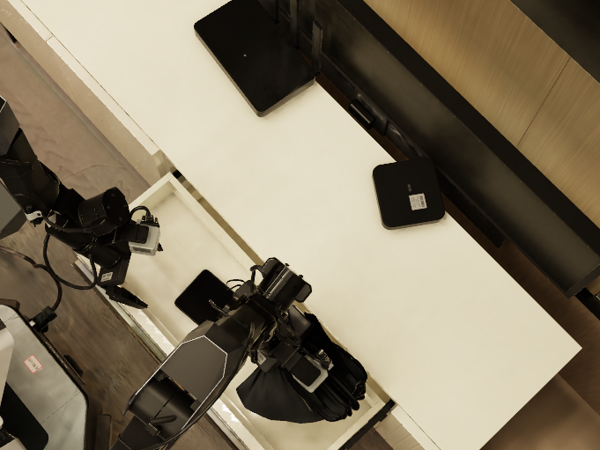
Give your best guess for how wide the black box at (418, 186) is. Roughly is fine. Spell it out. Eleven centimetres.
